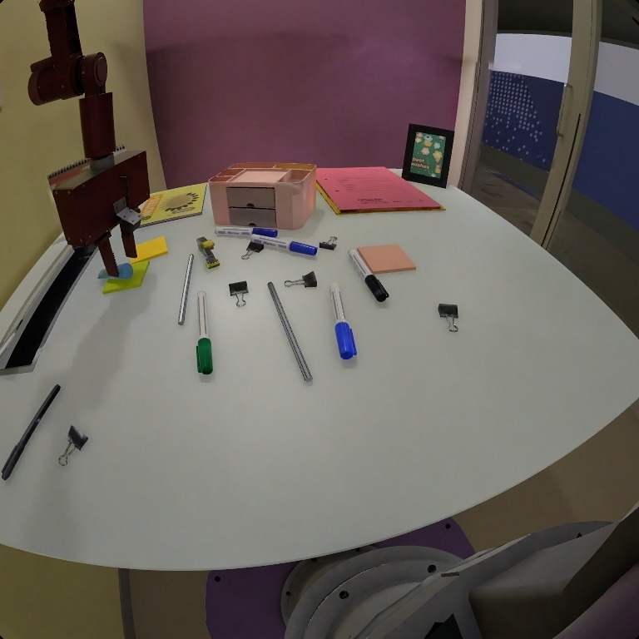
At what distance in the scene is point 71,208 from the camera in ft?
0.903

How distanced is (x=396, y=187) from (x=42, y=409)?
84.9cm

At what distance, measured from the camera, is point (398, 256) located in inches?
19.24

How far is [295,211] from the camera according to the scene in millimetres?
544

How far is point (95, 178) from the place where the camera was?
29.0 centimetres

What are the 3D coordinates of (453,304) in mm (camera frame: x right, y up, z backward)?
(182, 20, -392)

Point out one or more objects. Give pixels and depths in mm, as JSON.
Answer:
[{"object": "yellow folder", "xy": [437, 208], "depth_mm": 660}, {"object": "grey cable hatch", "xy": [2, 372], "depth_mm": 293}, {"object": "yellow notebook", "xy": [165, 205], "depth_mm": 686}, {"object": "pink folder", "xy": [358, 182], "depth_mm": 757}, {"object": "pink organizer", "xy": [287, 187], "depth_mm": 513}]

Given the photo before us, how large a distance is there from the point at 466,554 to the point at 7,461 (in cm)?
77.4

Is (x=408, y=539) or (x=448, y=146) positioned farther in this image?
(x=448, y=146)

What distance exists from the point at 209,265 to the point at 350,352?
28.0 cm

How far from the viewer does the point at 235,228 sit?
546 mm

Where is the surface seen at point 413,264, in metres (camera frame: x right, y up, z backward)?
(0.151, 0.088, -0.473)

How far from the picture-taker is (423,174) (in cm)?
81.2

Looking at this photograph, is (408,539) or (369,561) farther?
(408,539)

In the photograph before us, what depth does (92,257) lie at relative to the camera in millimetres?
524

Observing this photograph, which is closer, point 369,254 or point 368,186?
point 369,254

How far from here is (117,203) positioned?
35.1 cm

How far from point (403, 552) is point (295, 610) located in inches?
3.55
